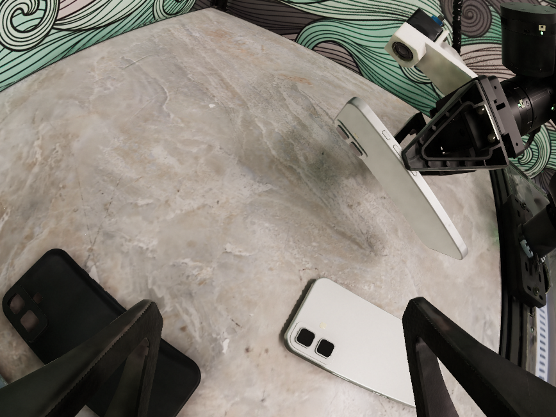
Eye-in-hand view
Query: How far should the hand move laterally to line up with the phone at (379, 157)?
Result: 2.9 in right
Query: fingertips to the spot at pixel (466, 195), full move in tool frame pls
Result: 11.6 in right / 4.5 in down / 11.0 in forward
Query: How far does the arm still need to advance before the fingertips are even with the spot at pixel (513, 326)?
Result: approximately 3.2 in
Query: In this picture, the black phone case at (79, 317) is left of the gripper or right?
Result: left
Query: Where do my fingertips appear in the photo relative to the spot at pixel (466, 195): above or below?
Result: below
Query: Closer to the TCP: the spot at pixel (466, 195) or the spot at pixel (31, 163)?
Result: the spot at pixel (31, 163)
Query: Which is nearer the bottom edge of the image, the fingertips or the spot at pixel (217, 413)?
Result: the spot at pixel (217, 413)
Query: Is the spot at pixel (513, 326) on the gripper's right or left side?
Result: right
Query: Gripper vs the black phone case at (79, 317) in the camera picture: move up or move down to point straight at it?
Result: down
